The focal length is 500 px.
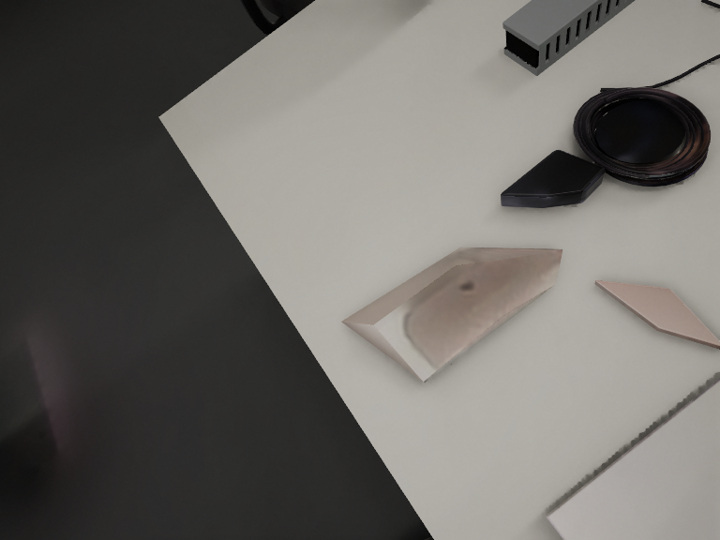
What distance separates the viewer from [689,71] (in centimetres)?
45.0

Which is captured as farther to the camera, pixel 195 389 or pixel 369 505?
pixel 195 389

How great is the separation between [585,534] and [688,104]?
13.65 inches

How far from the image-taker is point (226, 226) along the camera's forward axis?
1.511m

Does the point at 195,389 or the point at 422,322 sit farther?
the point at 195,389

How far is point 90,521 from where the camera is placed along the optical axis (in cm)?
124.7

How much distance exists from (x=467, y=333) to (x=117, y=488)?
1.218 metres

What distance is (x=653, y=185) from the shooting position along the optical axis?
417 millimetres

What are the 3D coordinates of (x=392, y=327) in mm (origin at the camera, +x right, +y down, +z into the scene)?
(26, 47, 409)

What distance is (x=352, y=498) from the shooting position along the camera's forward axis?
1.092 m

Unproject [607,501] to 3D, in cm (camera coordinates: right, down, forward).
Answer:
(14.5, 13.6, 29.3)

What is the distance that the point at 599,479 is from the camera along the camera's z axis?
0.979 feet

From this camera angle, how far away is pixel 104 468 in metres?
1.297

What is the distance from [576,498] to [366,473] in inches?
34.40

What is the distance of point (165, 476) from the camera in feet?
4.063

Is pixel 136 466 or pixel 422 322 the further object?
pixel 136 466

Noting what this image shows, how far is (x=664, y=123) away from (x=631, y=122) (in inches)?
0.98
